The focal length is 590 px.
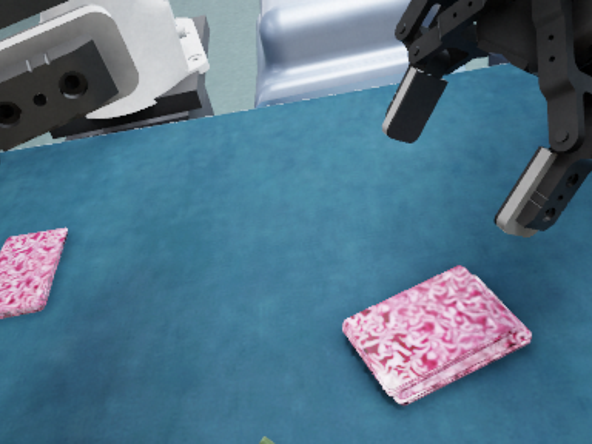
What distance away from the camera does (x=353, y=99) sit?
22.79 inches

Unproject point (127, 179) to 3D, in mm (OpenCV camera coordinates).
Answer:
(-159, -40, 550)

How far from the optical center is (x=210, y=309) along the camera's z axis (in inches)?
16.10

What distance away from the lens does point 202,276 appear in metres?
0.43

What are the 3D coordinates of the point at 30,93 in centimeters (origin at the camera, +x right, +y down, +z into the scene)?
(-5.9, -2.9, 12.9)

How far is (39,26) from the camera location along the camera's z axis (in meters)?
0.13

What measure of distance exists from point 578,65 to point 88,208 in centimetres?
41.7

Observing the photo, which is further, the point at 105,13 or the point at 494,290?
the point at 494,290

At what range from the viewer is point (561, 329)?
1.140 feet

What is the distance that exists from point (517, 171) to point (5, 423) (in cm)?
40.1

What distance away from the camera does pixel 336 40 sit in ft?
2.35

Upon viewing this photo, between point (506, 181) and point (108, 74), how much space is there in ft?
1.23

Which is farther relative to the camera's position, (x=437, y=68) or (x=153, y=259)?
(x=153, y=259)

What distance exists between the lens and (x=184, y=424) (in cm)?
34.5

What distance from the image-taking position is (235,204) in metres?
0.49

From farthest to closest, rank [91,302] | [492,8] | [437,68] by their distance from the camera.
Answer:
1. [91,302]
2. [437,68]
3. [492,8]

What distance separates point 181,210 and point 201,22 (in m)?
0.35
